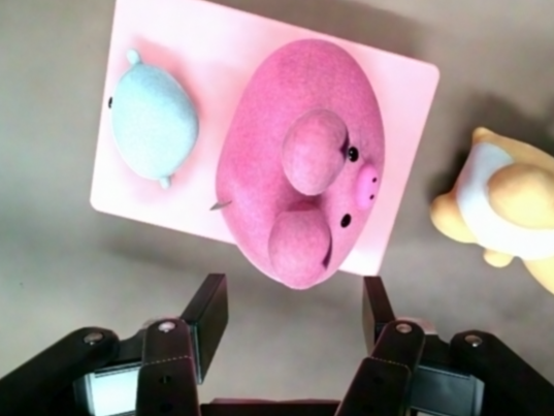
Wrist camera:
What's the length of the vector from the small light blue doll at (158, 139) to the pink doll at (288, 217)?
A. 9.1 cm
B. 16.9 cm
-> B.
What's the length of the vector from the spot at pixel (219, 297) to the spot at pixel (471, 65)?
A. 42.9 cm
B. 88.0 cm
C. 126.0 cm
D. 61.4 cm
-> A.
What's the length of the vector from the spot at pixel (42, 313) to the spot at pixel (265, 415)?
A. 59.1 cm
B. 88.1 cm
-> A.
